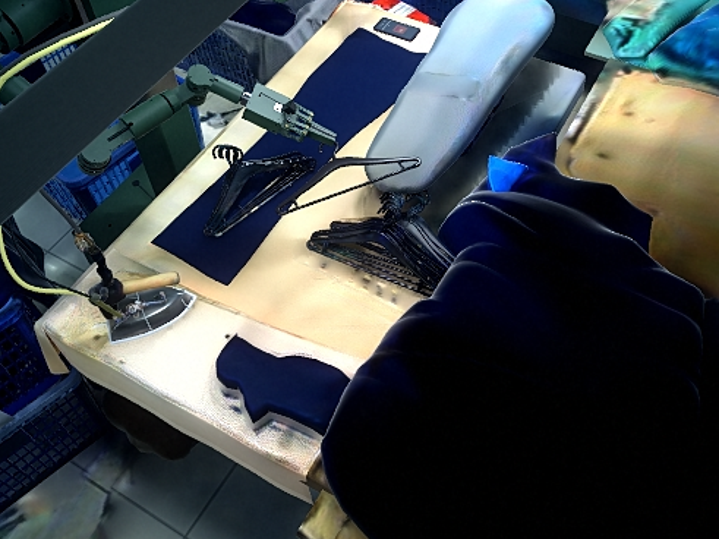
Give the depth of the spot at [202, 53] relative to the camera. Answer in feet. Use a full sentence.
The camera sees the spot at [202, 53] at a depth of 10.8 ft.
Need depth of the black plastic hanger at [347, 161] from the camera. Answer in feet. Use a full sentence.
From where the picture was taken, the black plastic hanger at [347, 161] is about 5.6 ft away.
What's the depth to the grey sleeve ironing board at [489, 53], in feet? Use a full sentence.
The grey sleeve ironing board at [489, 53] is at a depth of 6.6 ft.
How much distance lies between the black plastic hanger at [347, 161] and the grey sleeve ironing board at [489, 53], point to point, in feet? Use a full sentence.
The distance separating the black plastic hanger at [347, 161] and the grey sleeve ironing board at [489, 53] is roughly 2.0 ft.
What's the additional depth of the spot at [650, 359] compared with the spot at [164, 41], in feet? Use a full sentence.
The offset in depth of the spot at [650, 359] relative to the spot at [164, 41] is 3.5 ft.
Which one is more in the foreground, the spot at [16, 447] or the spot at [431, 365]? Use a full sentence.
Checking the spot at [16, 447] against the spot at [431, 365], the one with less depth is the spot at [431, 365].
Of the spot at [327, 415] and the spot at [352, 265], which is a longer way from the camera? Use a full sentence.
Between the spot at [327, 415] and the spot at [352, 265], the object deeper in the scene is the spot at [352, 265].
